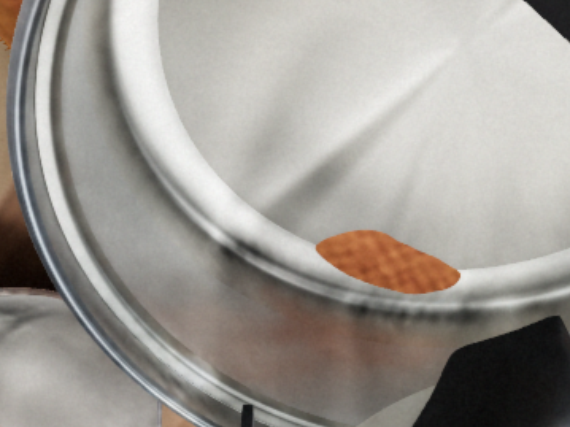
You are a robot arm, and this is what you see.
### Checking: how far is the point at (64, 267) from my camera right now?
13.9 cm

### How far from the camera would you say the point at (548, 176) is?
16.6 cm

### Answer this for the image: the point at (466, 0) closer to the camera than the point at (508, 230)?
yes

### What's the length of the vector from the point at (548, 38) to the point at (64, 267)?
6.4 cm

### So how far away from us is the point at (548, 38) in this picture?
15.2 cm

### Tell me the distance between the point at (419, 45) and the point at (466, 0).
0.8 cm

